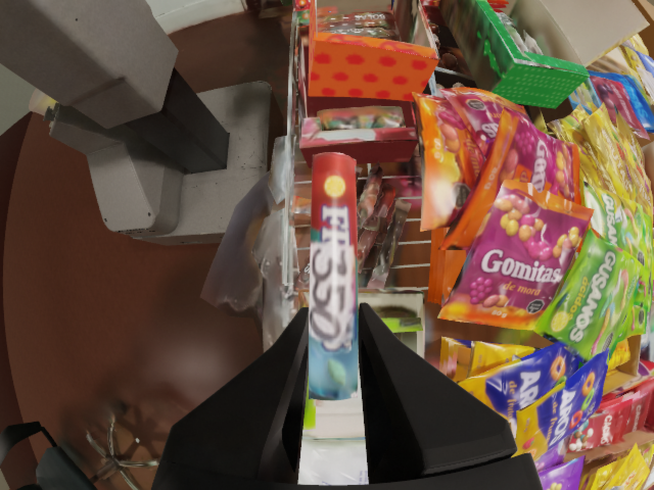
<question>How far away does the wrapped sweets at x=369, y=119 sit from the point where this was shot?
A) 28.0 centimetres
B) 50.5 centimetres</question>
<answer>A</answer>
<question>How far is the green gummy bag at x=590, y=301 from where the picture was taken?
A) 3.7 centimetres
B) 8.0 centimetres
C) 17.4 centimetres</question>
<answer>C</answer>
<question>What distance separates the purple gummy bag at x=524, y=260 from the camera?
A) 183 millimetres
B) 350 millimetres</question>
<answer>A</answer>
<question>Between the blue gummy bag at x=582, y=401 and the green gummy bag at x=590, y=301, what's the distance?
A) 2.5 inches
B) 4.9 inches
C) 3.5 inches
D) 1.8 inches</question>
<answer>B</answer>
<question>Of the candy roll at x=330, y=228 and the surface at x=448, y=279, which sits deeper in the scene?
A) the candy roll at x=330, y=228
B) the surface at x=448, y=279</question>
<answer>B</answer>
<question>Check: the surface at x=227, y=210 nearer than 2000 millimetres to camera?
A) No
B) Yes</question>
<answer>B</answer>
